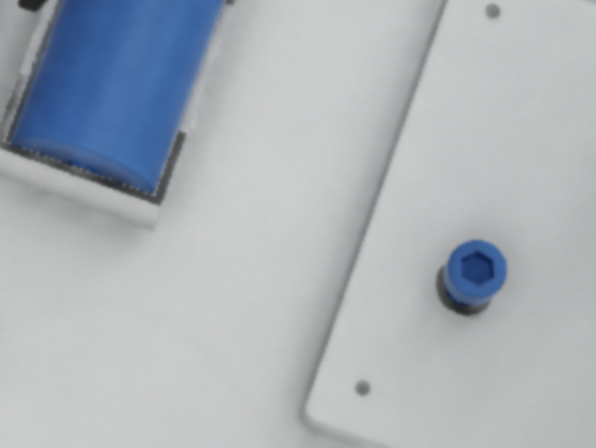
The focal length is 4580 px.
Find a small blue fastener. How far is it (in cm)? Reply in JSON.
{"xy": [479, 283], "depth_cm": 97.8}
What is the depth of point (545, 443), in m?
0.983
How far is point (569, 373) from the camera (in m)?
0.987
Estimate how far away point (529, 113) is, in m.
1.003
